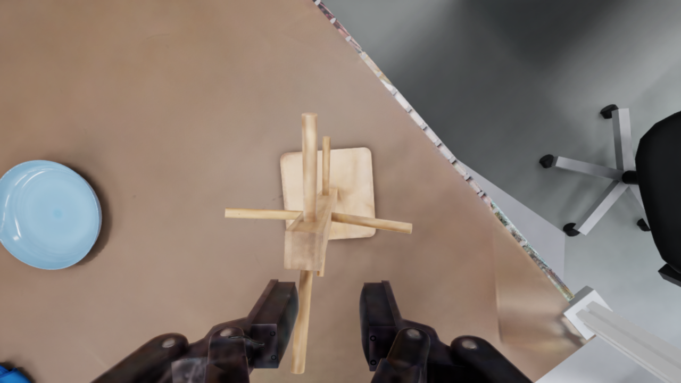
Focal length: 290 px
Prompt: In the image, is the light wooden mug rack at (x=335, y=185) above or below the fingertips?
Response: above

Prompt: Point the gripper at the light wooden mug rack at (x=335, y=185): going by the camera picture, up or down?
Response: up

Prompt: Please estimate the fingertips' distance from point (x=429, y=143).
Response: 404 mm

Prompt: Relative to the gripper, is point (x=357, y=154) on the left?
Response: no

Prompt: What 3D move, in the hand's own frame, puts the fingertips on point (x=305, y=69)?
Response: left by 66 mm; up by 240 mm; forward by 357 mm

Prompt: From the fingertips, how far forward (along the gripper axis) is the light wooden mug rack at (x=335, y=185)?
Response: 344 mm

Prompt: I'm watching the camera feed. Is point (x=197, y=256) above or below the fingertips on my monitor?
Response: above

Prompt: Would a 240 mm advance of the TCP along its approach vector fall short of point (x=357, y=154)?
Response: yes

